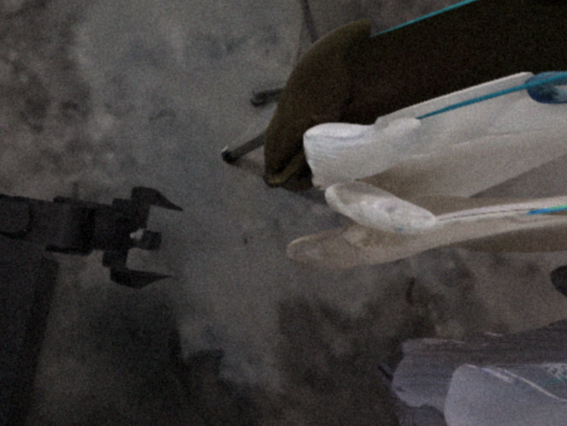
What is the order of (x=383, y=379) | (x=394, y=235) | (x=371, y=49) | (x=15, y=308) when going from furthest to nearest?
(x=15, y=308), (x=383, y=379), (x=394, y=235), (x=371, y=49)

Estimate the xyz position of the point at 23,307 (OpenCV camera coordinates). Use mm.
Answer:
(-613, 223, 1317)

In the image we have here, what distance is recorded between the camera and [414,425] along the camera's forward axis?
73.7 centimetres

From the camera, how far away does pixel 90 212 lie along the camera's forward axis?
2.564 feet

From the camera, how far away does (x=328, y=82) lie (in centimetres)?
65.8

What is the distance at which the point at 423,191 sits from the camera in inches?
35.30

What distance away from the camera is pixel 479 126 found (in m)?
0.590

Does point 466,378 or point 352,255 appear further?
point 352,255

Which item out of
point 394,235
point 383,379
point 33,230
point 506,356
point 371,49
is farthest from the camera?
point 383,379

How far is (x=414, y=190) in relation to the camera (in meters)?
0.877

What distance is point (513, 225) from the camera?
566 millimetres

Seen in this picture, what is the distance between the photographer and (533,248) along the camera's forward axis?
0.867 meters

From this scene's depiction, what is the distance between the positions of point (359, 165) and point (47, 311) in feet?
3.862

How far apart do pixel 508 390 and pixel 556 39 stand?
355mm

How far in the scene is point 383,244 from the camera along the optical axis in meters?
0.675

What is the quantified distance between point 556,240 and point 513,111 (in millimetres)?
310

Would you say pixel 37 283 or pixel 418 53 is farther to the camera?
pixel 37 283

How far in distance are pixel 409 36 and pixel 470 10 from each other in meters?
0.055

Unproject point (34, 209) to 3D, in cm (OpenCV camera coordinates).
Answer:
(-32.6, -0.4, 73.5)

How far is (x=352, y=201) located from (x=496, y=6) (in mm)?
222

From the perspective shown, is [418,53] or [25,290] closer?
[418,53]

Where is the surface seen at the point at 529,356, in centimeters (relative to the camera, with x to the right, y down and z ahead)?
(30.7, 18.2, 77.9)

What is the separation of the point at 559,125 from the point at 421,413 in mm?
346
